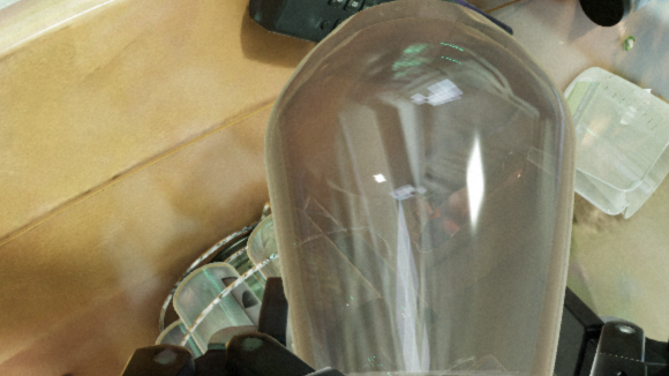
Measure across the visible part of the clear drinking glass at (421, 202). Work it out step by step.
Actual size ≈ 7.7 cm
Endpoints: (271, 202), (572, 202)
Apparent size = 572 - 271 = 301 px
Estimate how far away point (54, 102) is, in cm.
19.1
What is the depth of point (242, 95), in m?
0.252
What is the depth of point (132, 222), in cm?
26.1
